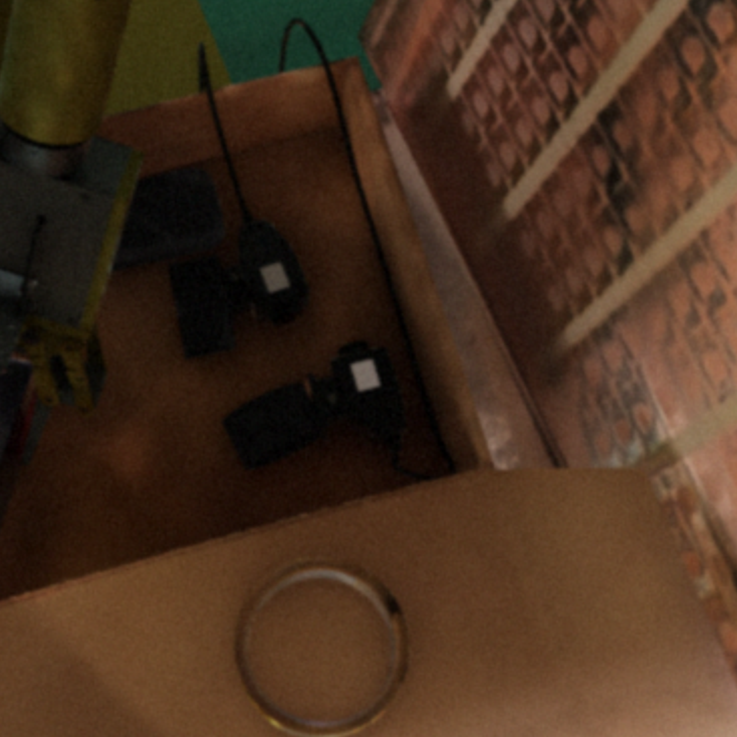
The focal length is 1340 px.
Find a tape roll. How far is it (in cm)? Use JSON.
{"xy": [308, 729], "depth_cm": 64.4}
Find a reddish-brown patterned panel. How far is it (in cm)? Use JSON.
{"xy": [404, 5], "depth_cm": 84.6}
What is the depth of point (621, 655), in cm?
66.7
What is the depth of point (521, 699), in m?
0.669
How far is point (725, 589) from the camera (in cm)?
68.4
